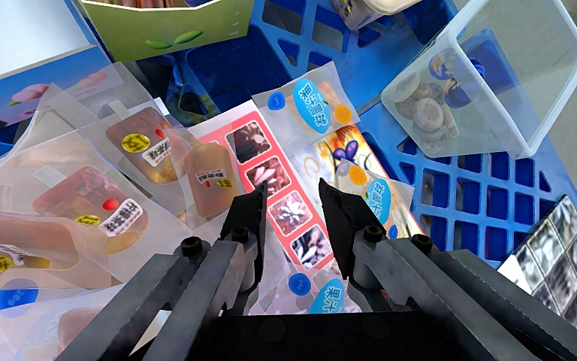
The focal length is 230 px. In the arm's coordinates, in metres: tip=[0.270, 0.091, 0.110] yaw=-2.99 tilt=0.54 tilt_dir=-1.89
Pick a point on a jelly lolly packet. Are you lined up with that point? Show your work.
Jelly lolly packet: at (207, 185)
Spot straight below the gripper: (261, 190)
Offset right in the picture ≈ -0.047 m
Offset up in the picture ≈ 0.001 m
Picture right, in the arm's axes = (cos(yaw), sin(yaw)) = (cos(-2.99), sin(-2.99)) = (-0.989, -0.151)
Picture up, in the arm's axes = (-sin(yaw), cos(yaw)) = (0.151, -0.989)
Move = offset right · picture right + offset up · picture up = -0.047 · (-0.989, -0.151) + 0.001 · (0.151, -0.989) = (0.047, 0.006) m
Goal = tip + move = (0.270, 0.091) + (0.047, 0.006) = (0.317, 0.097) m
Length of the move = √(0.047² + 0.006²) = 0.047 m
Lined up (within 0.02 m)? 0.047 ≥ 0.02, so no
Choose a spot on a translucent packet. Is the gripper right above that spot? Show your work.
Translucent packet: at (291, 103)
Spot straight below the gripper: (261, 190)
Offset right in the picture ≈ 0.035 m
Offset up in the picture ≈ 0.095 m
Picture right, in the arm's axes = (cos(yaw), sin(yaw)) = (cos(-2.99), sin(-2.99)) = (-0.989, -0.151)
Picture up, in the arm's axes = (-sin(yaw), cos(yaw)) = (0.151, -0.989)
Move = offset right · picture right + offset up · picture up = 0.035 · (-0.989, -0.151) + 0.095 · (0.151, -0.989) = (-0.020, -0.099) m
Goal = tip + move = (0.270, 0.091) + (-0.020, -0.099) = (0.250, -0.008) m
Length of the move = √((-0.020)² + (-0.099)²) = 0.101 m
Lined up (within 0.02 m)? 0.101 ≥ 0.02, so no
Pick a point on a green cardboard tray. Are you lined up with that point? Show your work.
Green cardboard tray: at (118, 25)
Spot straight below the gripper: (261, 190)
Offset right in the picture ≈ -0.118 m
Offset up in the picture ≈ 0.127 m
Picture right, in the arm's axes = (cos(yaw), sin(yaw)) = (cos(-2.99), sin(-2.99)) = (-0.989, -0.151)
Picture up, in the arm's axes = (-sin(yaw), cos(yaw)) = (0.151, -0.989)
Move = offset right · picture right + offset up · picture up = -0.118 · (-0.989, -0.151) + 0.127 · (0.151, -0.989) = (0.136, -0.108) m
Goal = tip + move = (0.270, 0.091) + (0.136, -0.108) = (0.406, -0.017) m
Length of the move = √(0.136² + (-0.108)²) = 0.174 m
Lined up (within 0.02 m)? 0.174 ≥ 0.02, so no
